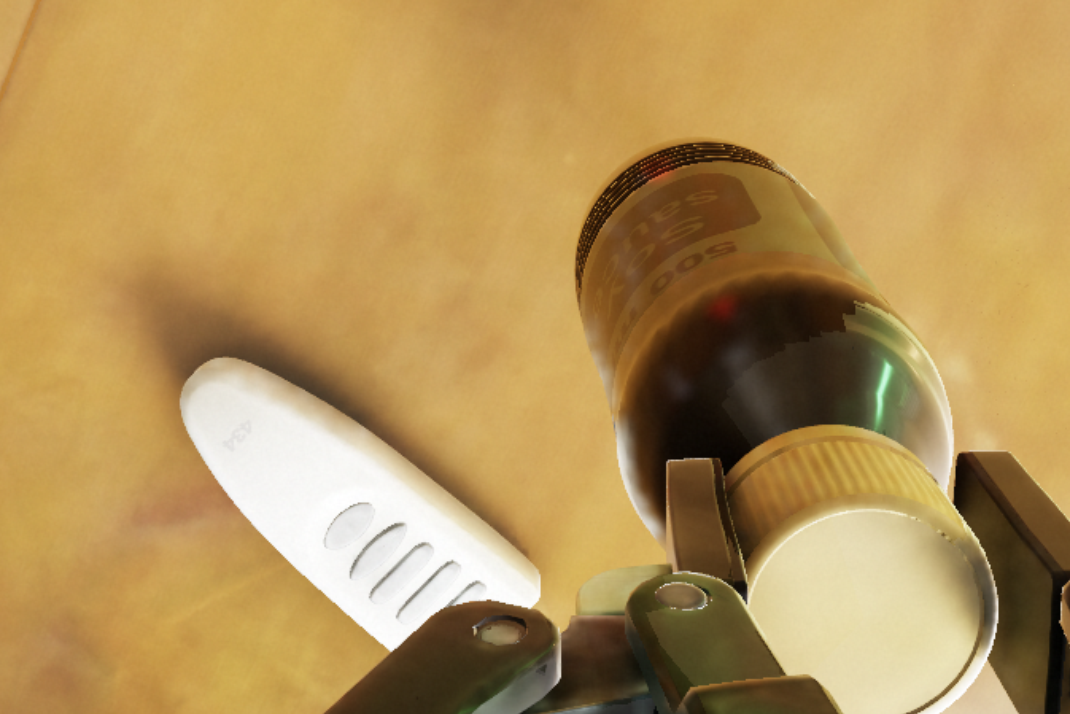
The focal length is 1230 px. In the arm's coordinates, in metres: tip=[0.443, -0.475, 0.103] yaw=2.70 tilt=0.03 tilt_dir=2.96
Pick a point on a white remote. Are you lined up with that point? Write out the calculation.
White remote: at (298, 473)
Going straight down, the gripper lands at: (682, 250)
Gap right in the picture: about -0.118 m
Gap up in the picture: about -0.071 m
Picture right, in the arm's axes = (cos(yaw), sin(yaw)) = (cos(2.70), sin(2.70)) = (-0.904, 0.427)
Picture up, in the arm's axes = (-sin(yaw), cos(yaw)) = (-0.427, -0.904)
Move = gap right * picture right + gap up * picture up = -0.118 * (-0.904, 0.427) + (-0.071) * (-0.427, -0.904) = (0.137, 0.014) m
Goal = tip + move = (0.443, -0.475) + (0.137, 0.014) = (0.580, -0.461) m
Length of the move = sqrt(0.137^2 + 0.014^2) = 0.138 m
Lined up (within 0.02 m)? 0.138 >= 0.02, so no
